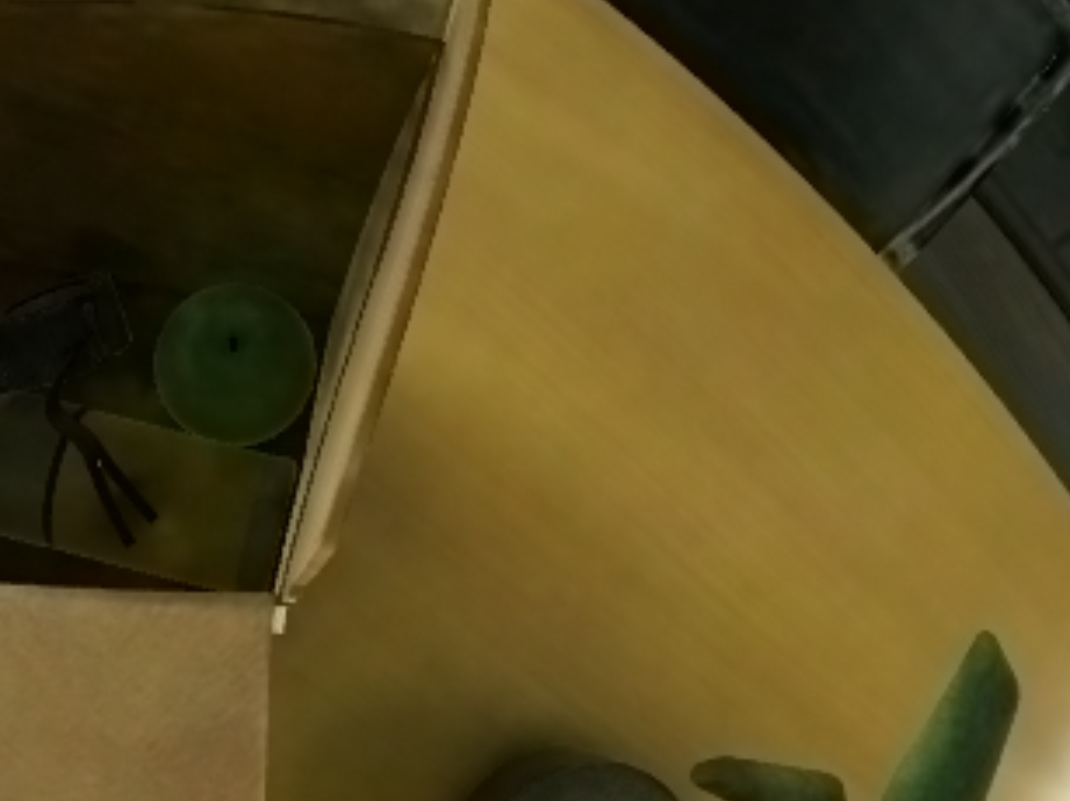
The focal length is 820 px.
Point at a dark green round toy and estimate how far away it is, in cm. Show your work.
Location: (242, 374)
Endpoints: (177, 421), (292, 306)
Apparent size = √((292 − 177)² + (421 − 306)²) = 163 px
Actual size ≈ 7.2 cm
Distance = focal length × actual size ÷ apparent size = 820 × 7.2 ÷ 163 = 36.2 cm
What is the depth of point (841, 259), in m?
0.532
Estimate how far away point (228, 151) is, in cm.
25.9
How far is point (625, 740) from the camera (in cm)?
44.8
